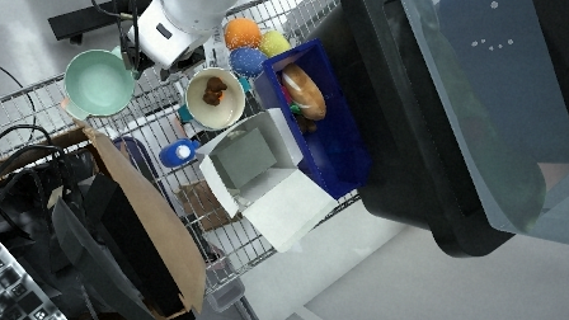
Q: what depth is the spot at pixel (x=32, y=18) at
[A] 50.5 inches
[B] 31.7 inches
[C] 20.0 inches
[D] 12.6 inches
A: [A] 50.5 inches
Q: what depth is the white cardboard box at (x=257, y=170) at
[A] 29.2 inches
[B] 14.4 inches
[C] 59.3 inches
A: [A] 29.2 inches
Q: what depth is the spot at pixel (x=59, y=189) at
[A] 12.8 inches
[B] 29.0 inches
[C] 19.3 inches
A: [C] 19.3 inches
